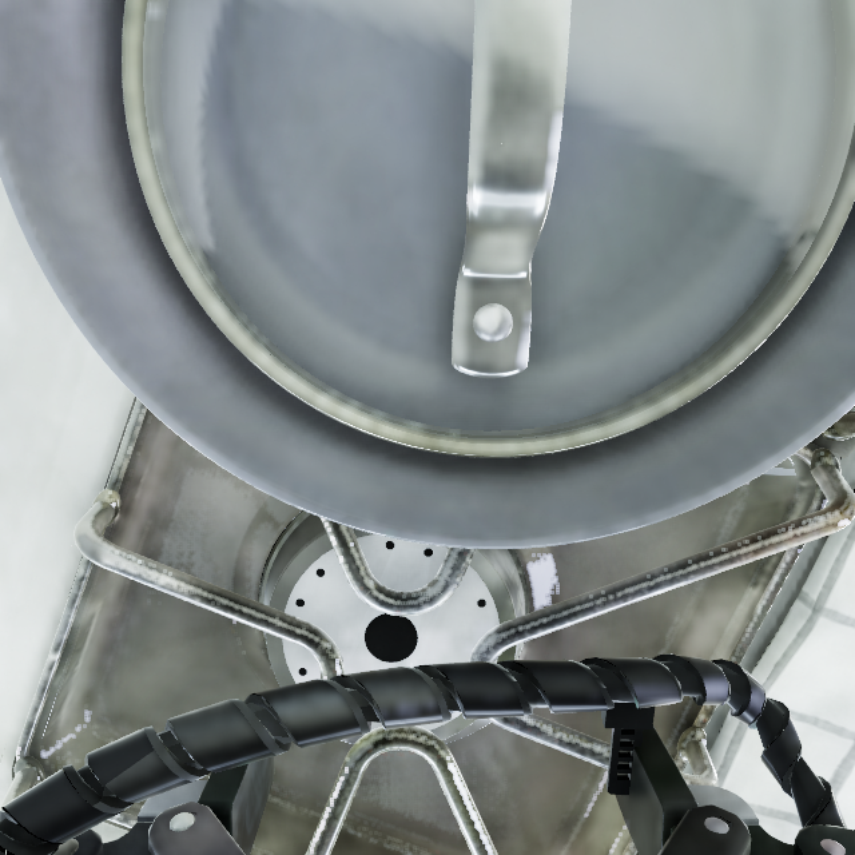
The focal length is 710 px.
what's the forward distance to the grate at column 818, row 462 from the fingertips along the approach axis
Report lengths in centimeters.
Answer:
4.5
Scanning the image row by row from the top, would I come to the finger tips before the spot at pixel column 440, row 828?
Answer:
yes
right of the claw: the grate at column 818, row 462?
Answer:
yes
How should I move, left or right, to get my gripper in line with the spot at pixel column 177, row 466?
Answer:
left
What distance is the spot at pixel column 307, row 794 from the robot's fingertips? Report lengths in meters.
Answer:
0.123
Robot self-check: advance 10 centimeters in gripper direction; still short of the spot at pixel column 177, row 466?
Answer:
no
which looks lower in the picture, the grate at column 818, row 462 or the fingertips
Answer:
the fingertips
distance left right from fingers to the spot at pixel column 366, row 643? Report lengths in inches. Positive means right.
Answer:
-1.0
